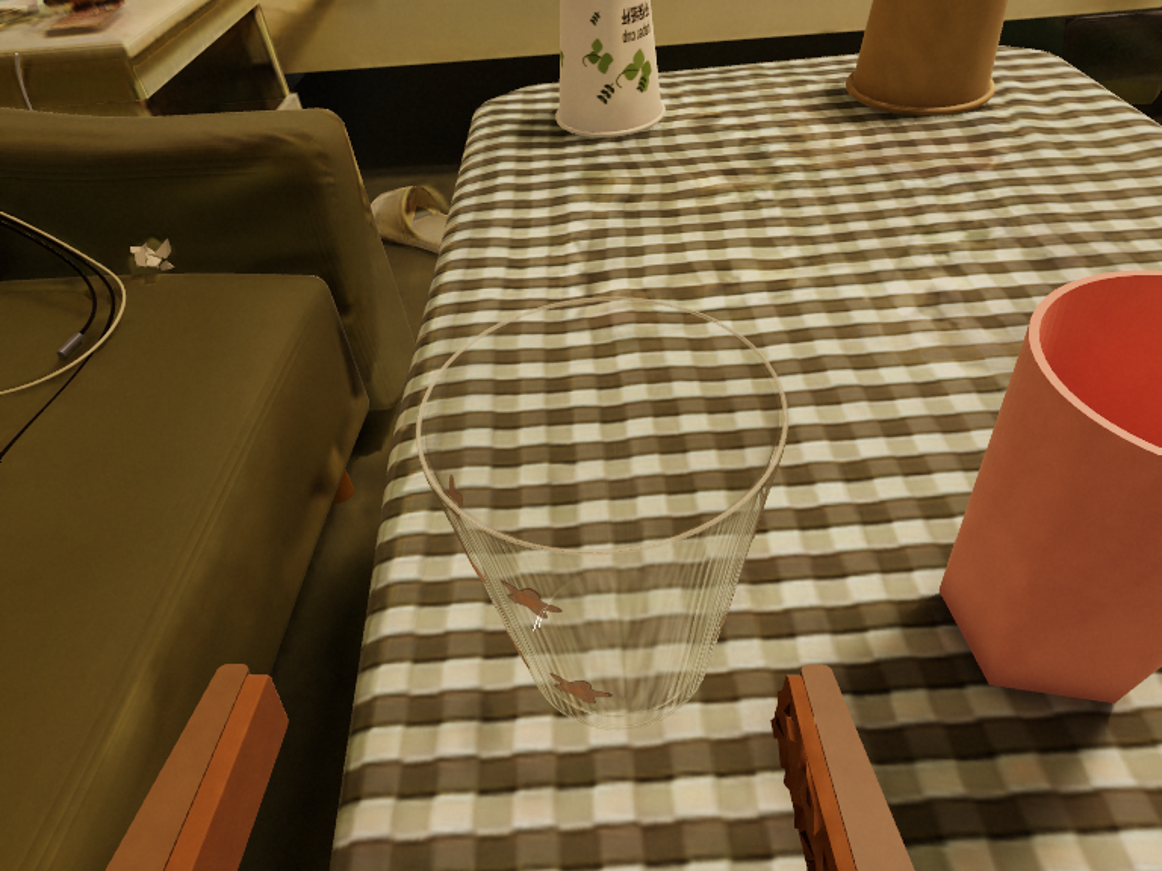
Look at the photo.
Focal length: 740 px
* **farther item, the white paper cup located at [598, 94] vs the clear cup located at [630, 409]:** The white paper cup.
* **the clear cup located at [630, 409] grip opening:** 7.0 cm.
